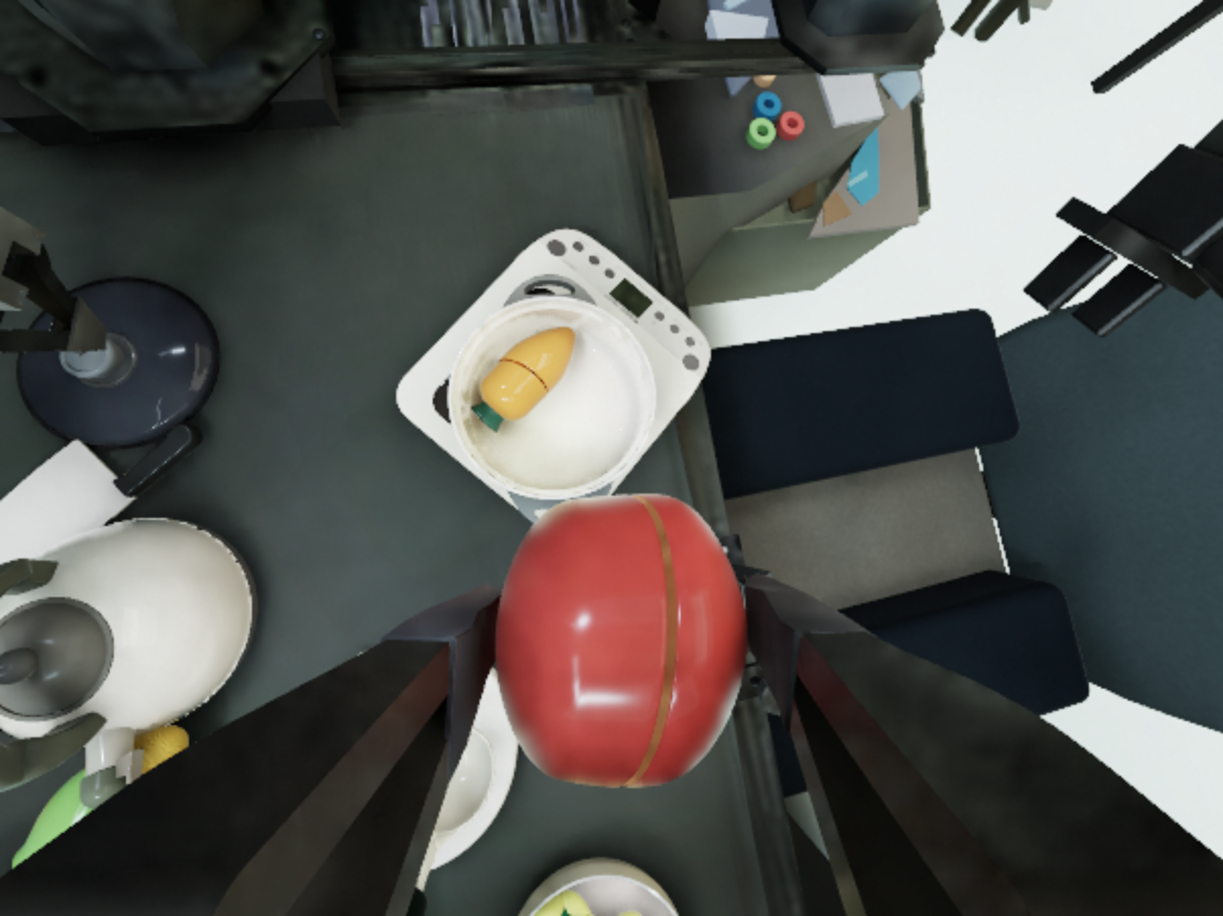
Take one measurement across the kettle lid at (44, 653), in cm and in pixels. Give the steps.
Actual size ≈ 5.9 cm
Opposite edges: (44, 599), (44, 721)
Size in pixels = 721 - 599 = 122 px
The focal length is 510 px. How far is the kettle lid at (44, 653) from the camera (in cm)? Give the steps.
Depth = focal length * actual size / size in pixels = 510 * 5.9 / 122 = 24.7 cm
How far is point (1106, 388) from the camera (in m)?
0.552
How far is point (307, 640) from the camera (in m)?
0.339
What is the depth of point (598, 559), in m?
0.092
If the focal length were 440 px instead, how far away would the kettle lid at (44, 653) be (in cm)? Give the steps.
Depth = focal length * actual size / size in pixels = 440 * 5.9 / 122 = 21.3 cm
